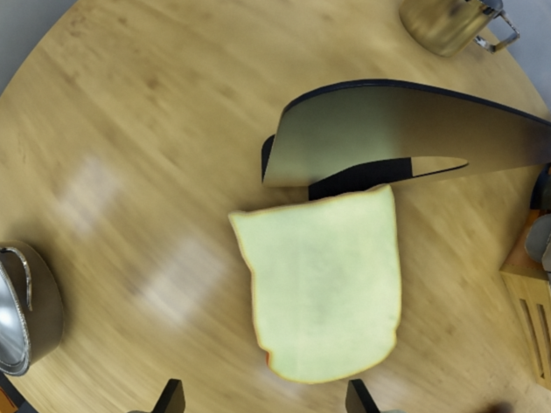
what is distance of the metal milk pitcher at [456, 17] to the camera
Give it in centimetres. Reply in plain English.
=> From the lens, the metal milk pitcher at [456, 17] is about 14.1 cm away.
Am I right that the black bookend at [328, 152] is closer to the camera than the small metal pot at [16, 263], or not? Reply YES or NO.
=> YES
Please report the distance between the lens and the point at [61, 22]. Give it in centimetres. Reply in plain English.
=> Seen from the camera, the point at [61, 22] lies at a depth of 17.0 cm.
